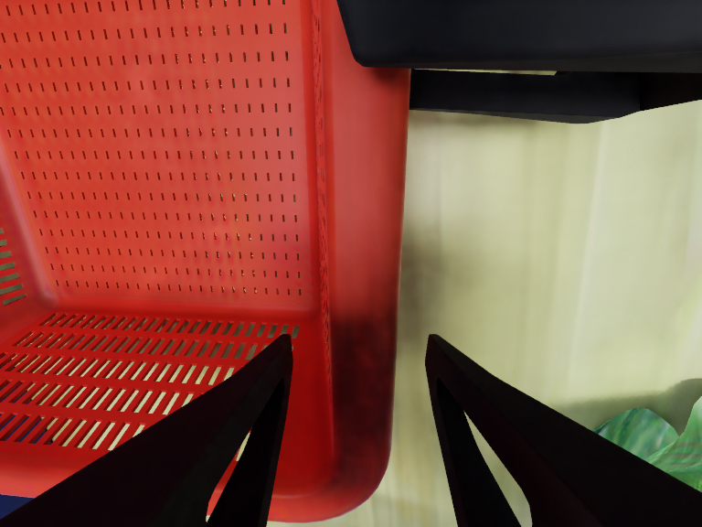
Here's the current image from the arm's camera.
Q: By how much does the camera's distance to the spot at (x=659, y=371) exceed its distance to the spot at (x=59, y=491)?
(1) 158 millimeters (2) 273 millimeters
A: 1
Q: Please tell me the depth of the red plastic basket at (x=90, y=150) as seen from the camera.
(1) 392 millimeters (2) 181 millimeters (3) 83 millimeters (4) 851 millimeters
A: 2
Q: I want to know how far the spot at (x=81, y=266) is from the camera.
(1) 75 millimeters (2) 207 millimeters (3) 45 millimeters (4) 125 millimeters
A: 2
